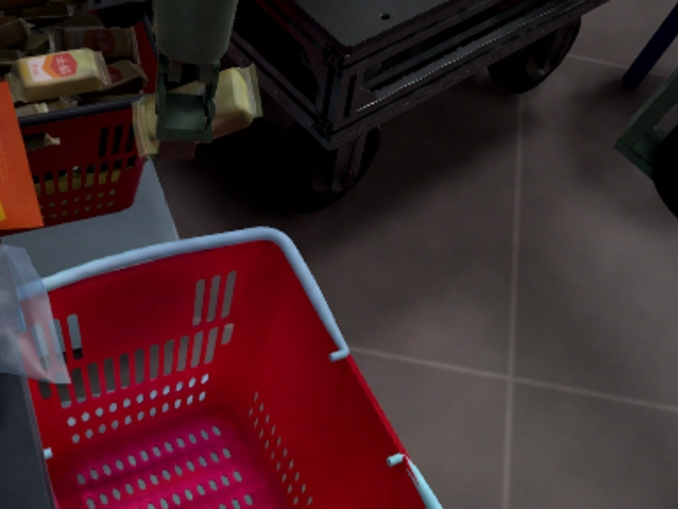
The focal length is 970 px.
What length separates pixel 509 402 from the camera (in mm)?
1108

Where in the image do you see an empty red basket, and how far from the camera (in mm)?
(322, 403), 796 mm

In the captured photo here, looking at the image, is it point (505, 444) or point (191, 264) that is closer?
point (191, 264)

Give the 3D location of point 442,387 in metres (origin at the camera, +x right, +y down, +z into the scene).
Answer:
(0.118, 0.153, 1.108)

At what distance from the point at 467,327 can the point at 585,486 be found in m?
0.23

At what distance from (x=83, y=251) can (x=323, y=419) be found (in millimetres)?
369

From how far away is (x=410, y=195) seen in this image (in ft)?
4.20

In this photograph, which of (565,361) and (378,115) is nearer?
(378,115)

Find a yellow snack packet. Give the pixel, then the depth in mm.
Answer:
(69, 69), 908 mm

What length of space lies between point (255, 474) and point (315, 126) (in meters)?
0.35

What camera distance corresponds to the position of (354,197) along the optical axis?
4.151 feet

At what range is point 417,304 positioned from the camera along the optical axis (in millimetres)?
1174

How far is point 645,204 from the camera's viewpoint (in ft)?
4.34

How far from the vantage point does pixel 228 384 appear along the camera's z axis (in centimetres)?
91.6

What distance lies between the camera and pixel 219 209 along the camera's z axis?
4.018 feet

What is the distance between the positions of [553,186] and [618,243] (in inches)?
4.69

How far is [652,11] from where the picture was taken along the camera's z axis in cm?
159.3

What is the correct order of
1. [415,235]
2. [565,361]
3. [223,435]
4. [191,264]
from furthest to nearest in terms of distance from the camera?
[415,235], [565,361], [223,435], [191,264]

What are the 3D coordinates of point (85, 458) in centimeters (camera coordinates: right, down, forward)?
(-22.6, 18.2, 87.8)
